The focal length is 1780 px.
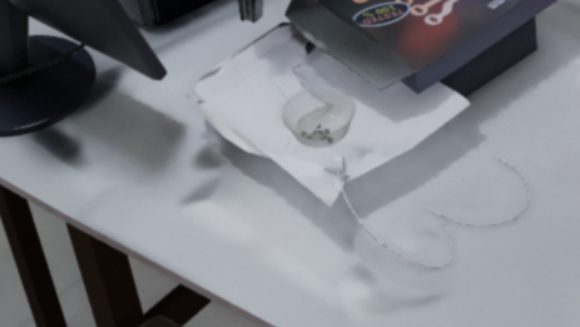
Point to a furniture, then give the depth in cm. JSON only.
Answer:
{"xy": [29, 263], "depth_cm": 308.4}

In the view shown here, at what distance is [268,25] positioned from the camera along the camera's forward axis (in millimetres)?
2556

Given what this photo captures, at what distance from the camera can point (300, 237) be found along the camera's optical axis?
7.247 ft

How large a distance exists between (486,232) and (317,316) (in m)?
0.239

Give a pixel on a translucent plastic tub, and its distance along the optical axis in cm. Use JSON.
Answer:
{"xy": [321, 103], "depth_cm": 230.7}

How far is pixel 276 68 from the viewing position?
7.898 ft

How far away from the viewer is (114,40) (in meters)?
2.301

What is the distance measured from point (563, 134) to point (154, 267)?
0.550m

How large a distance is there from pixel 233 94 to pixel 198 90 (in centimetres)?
4.8

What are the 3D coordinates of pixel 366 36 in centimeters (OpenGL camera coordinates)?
(9.9, 16.4, -231.1)

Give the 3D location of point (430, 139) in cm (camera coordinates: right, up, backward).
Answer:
(18.3, 3.1, -231.6)

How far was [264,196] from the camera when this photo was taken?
2.277m

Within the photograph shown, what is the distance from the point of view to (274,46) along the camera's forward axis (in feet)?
7.999

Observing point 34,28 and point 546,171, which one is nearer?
point 546,171

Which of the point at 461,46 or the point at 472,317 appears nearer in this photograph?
the point at 472,317

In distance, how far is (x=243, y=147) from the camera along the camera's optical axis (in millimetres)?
2278

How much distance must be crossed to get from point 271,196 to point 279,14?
39.3 cm

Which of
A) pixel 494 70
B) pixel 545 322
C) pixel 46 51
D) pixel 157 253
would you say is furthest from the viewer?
pixel 46 51

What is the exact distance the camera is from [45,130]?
244.1 cm
